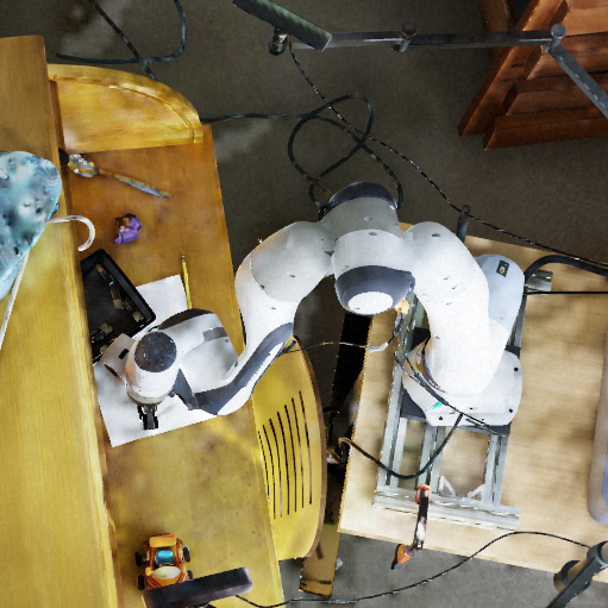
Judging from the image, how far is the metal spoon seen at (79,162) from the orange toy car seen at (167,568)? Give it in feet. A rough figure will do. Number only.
3

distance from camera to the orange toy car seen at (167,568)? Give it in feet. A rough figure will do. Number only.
11

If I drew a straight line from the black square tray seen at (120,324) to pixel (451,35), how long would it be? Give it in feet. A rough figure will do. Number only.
3

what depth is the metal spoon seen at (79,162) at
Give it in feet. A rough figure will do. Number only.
12

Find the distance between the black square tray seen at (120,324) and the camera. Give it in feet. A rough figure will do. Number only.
12

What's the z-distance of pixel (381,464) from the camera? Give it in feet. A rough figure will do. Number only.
12

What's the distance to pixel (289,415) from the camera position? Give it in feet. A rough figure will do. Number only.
12

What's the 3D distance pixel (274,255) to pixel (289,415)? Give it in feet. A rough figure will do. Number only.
2

